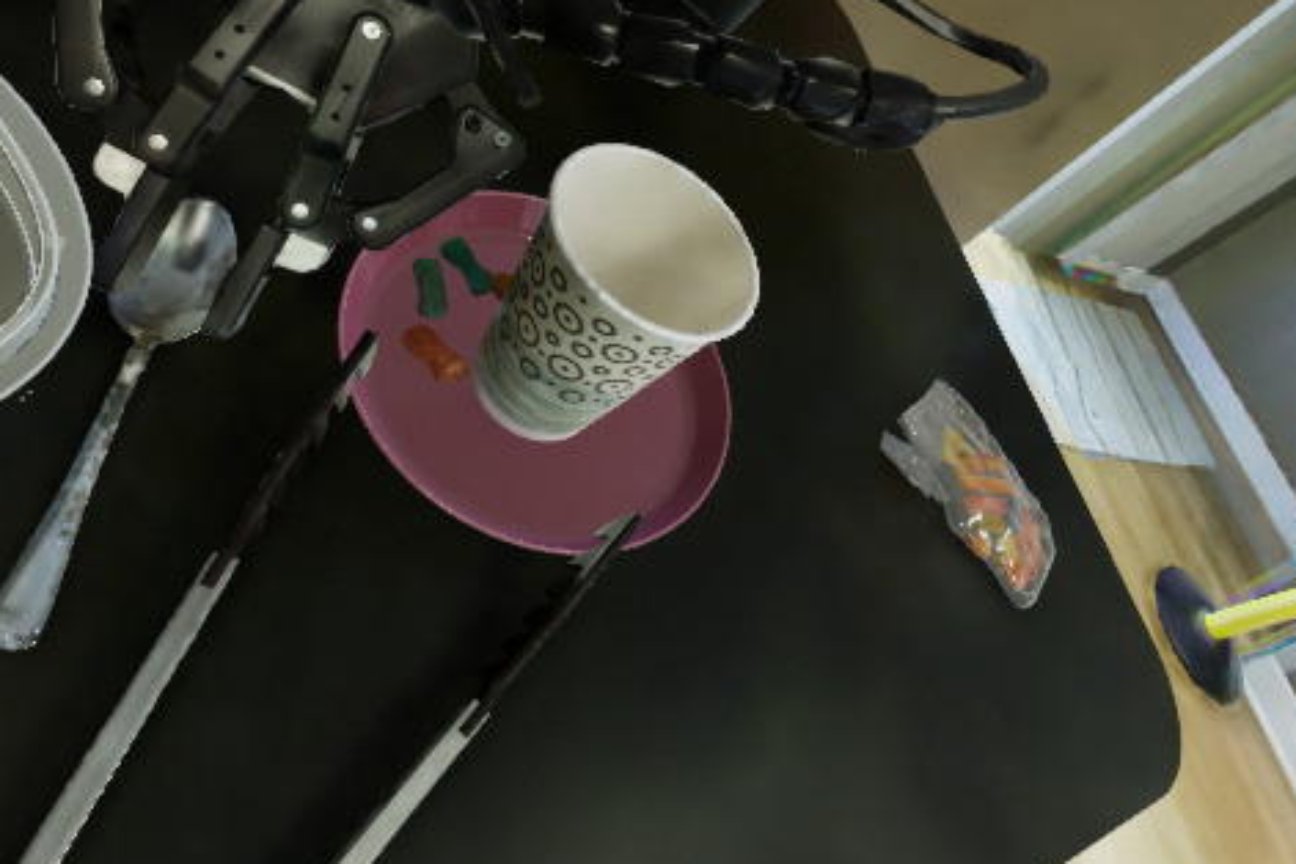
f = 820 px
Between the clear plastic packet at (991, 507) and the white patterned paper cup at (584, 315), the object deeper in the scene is the clear plastic packet.
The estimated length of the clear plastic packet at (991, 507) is 5 inches.
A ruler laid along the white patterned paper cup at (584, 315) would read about 5 inches.
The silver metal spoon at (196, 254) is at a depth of 12 inches.
